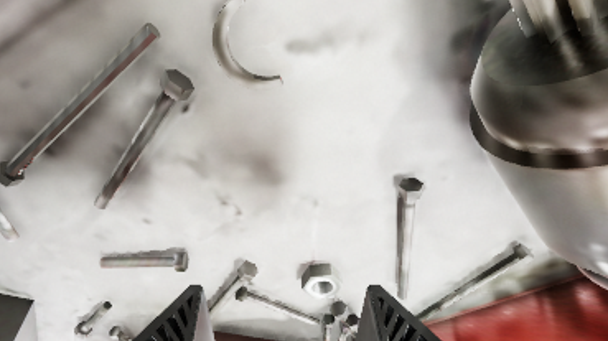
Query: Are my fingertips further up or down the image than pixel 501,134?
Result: down
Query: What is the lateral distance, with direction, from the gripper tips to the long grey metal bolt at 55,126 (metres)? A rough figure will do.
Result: left: 0.07 m
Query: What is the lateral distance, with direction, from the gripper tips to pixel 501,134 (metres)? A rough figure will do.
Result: right: 0.05 m
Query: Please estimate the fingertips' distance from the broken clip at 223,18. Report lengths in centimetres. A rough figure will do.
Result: ~8 cm
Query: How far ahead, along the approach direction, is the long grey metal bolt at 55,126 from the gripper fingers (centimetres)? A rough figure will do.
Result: ~4 cm
